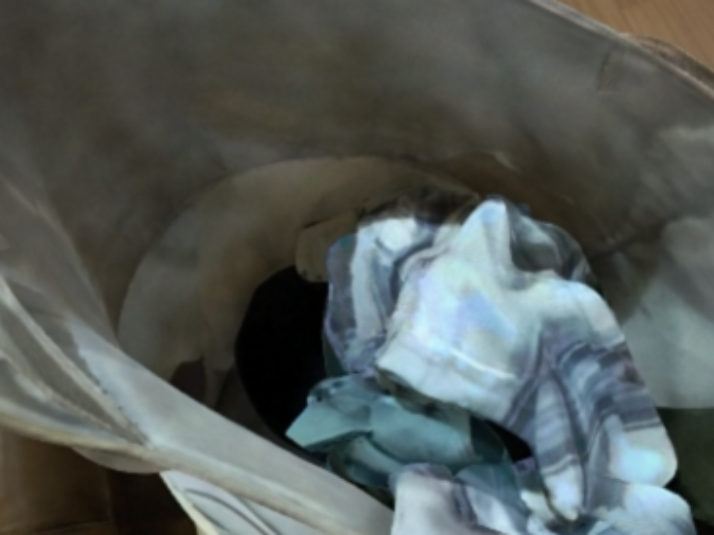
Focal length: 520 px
Is the spot at pixel 594,356 more in the foreground than the spot at pixel 512,236? Answer yes or no. -> yes
Which has the lower depth value, the spot at pixel 331,232 or the spot at pixel 654,475? -> the spot at pixel 654,475
The spot at pixel 222,195 and the spot at pixel 477,244: which one is nearer to the camera? -> the spot at pixel 477,244
How far back from the lens is the spot at pixel 226,141? -> 43.4 cm
